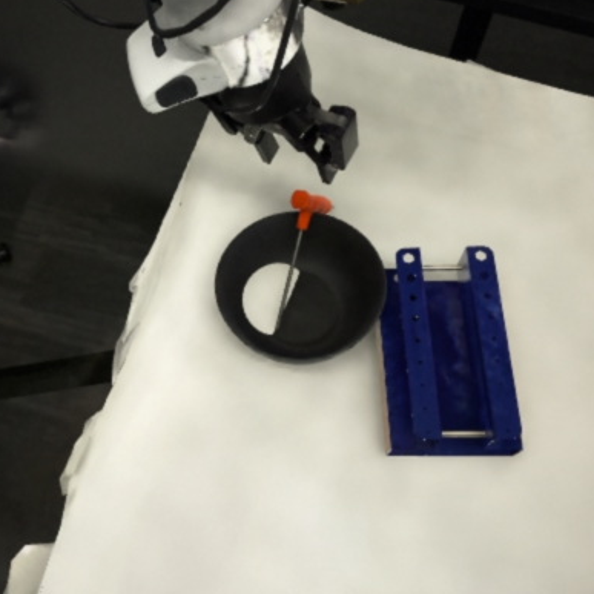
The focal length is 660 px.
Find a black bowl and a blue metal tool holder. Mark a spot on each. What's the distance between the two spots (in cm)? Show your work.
Black bowl: pixel (344, 272), depth ≈ 71.9 cm
Blue metal tool holder: pixel (436, 407), depth ≈ 58.5 cm
Difference in the image plane ≈ 13.7 cm
Depth difference = 71.9 - 58.5 = 13.4 cm
Distance = sqrt(difference in the image plane^2 + depth difference^2) = sqrt(13.7^2 + 13.4^2) = 19.2 cm
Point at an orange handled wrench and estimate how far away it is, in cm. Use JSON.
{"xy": [316, 204], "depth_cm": 68.2}
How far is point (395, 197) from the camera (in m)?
0.767
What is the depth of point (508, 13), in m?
0.867
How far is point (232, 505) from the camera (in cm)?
64.7
